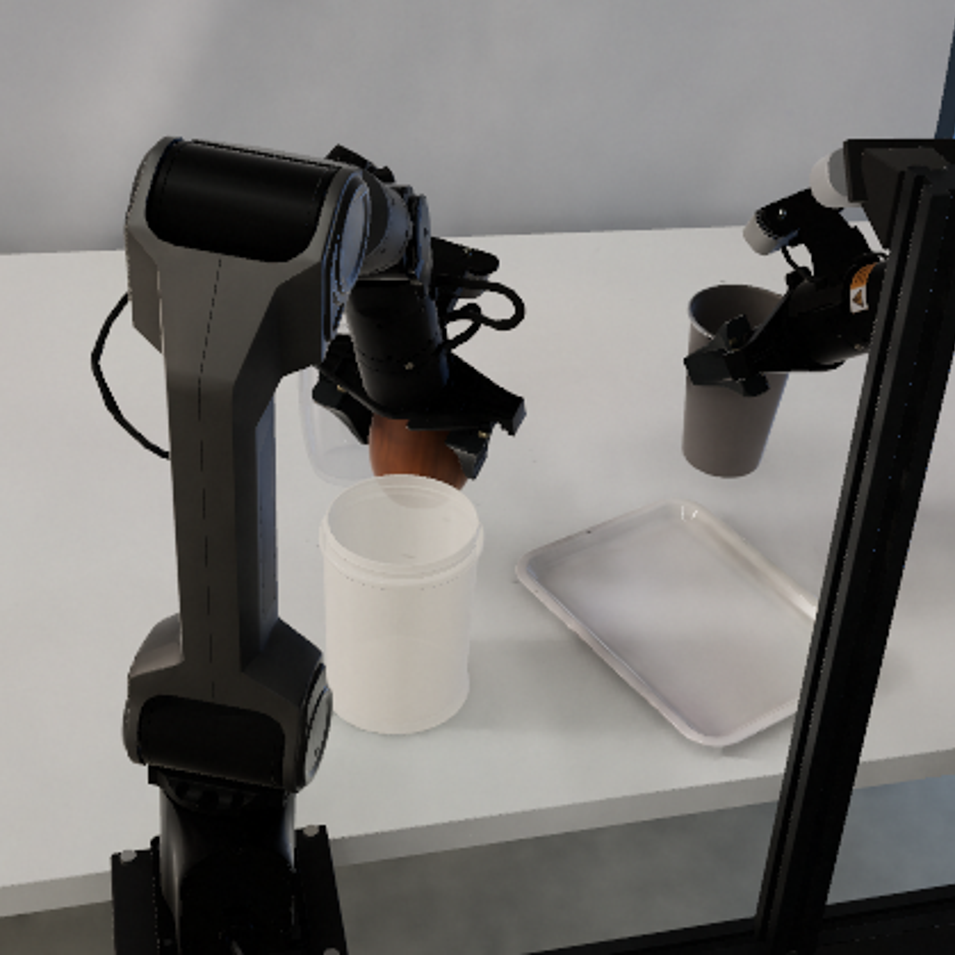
Q1. Looking at this picture, how long is the off-white cup near (422, 586)?
A1. approximately 0.17 meters

Q2. Do you know how wide the off-white cup near (422, 586) is?
A2. approximately 0.09 meters

Q3. From where this photo was taken, how far away is the white tray near (739, 632)?
A3. approximately 1.30 meters

